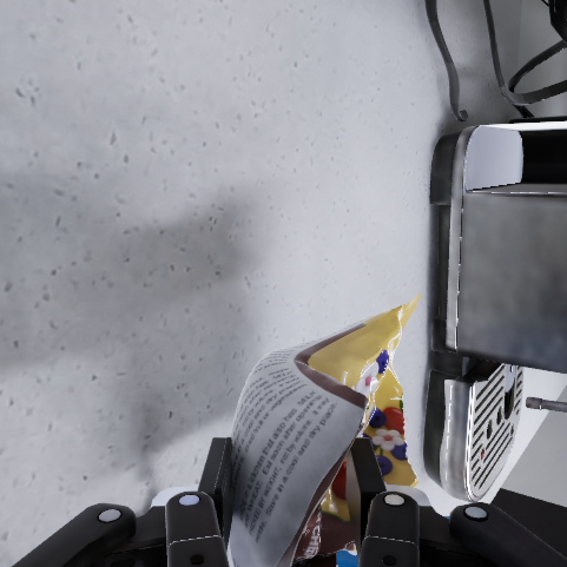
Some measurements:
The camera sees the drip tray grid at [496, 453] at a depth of 0.582 m.
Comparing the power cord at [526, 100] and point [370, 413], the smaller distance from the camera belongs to point [370, 413].
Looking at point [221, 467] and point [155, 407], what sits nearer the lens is point [221, 467].
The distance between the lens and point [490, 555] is 0.128 m.
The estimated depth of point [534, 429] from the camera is 0.947 m.
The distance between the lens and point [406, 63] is 0.430 m.
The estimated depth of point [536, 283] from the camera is 0.447 m.
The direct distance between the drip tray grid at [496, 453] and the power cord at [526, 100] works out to 0.335 m.
